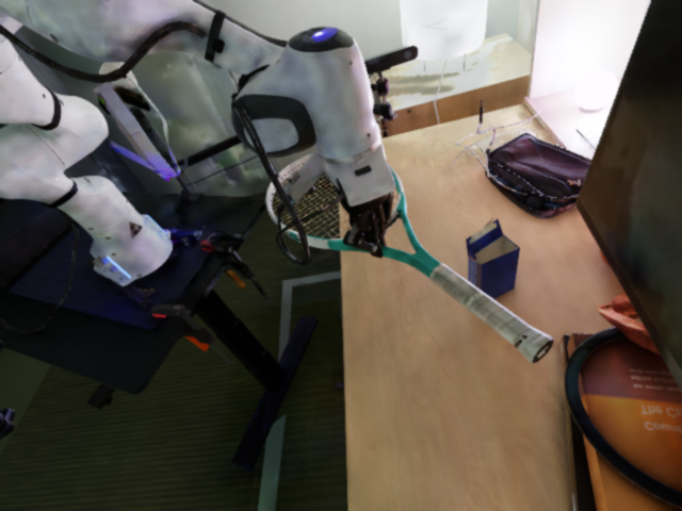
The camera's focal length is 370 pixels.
What depth would a depth sensor at the camera report for the surface at (405, 87)? [feet]
Answer: 4.7
The racket near (486, 310) is how far from the blue bandage box near (486, 254)? [feet]
Answer: 0.5
Is the racket near (486, 310) less than 2ft away from where the picture was taken? (Y/N)
Answer: Y
I'd like the distance from the camera to the blue bandage box near (486, 254). [feet]
Answer: 2.1
Tell me: the surface at (166, 212) or the surface at (266, 302), which is nearer the camera?
Answer: surface at (166, 212)
What's the depth to the surface at (82, 401)? [feet]
Answer: 5.7
I need to know: is the surface at (293, 496) nearer the camera than the surface at (98, 317) is? (Y/N)
Answer: N
How far away from the viewer does the surface at (263, 266) sit? [feet]
Answer: 6.6
